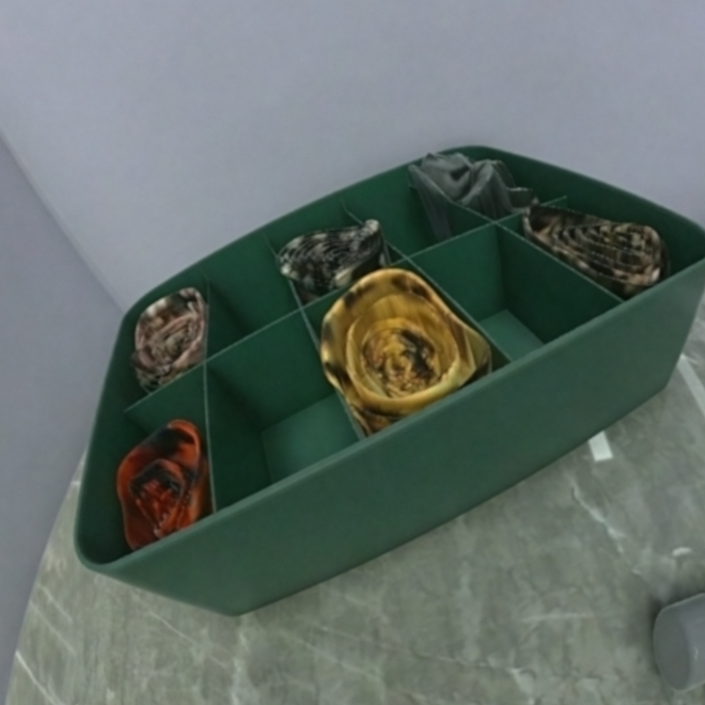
The blue grey bottle at pixel column 695, row 641 is how far from the camera? I need it in inches. Return JSON. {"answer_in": 2.8}
What's the depth to the spot at column 56, row 147? I need it in inches. Return JSON. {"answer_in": 11.6}
Need depth of the spot at column 599, row 391 from the camera. I need it in inches. Return JSON. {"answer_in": 5.7}
Measure the spot at column 566, row 128 to the blue grey bottle at pixel column 695, row 641, straight line. I need it in inches. Return JSON. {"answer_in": 14.5}
Please determine whether the spot at column 566, row 128 is closer to the camera than the spot at column 377, row 565. Return JSON. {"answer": false}
